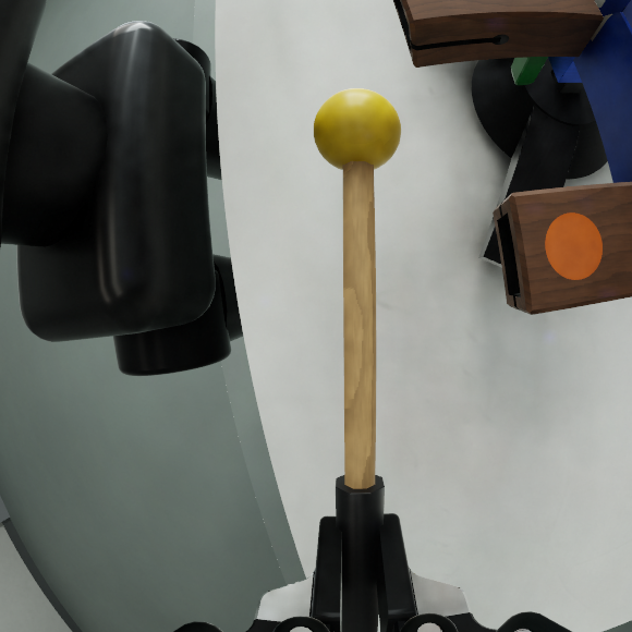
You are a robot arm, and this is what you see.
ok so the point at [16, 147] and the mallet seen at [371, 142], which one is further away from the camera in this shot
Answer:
point at [16, 147]
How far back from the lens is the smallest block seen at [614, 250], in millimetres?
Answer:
78
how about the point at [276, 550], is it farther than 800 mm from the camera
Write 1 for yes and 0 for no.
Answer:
1
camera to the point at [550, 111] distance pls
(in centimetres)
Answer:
15.1
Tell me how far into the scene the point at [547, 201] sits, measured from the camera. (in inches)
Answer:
3.3
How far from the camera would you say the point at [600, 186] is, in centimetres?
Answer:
7.7
